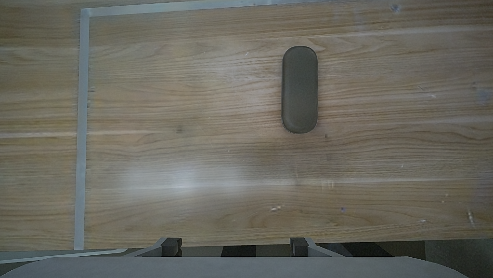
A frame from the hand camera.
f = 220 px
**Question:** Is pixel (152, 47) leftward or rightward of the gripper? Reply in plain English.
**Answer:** With the gripper as reference, pixel (152, 47) sits to the left.

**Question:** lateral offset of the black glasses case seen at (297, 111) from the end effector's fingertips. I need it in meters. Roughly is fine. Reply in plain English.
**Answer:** To line the gripper up with the black glasses case seen at (297, 111), it needs to move 0.10 m right.

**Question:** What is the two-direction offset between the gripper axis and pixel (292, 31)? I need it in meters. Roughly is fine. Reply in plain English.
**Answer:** The sideways and vertical offset from the gripper's axis to pixel (292, 31) is 0.10 m right and 0.30 m up.

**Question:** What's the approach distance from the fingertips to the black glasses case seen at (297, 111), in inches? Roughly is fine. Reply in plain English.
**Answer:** Depth-wise, along the approach, the black glasses case seen at (297, 111) lies in front of the fingers by 9 in.

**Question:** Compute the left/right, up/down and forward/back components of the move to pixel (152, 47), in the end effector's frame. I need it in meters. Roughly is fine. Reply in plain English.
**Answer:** Using the gripper's own axes, the move from the fingertips to pixel (152, 47) is 0.18 m left, 0.27 m up and 0.26 m forward.

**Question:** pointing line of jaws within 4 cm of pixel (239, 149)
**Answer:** No.

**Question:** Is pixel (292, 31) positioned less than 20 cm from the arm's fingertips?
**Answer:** No.

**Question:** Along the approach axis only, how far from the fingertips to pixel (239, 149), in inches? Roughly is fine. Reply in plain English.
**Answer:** Projected onto the approach axis, the distance from the fingertips to pixel (239, 149) comes to 10 in.

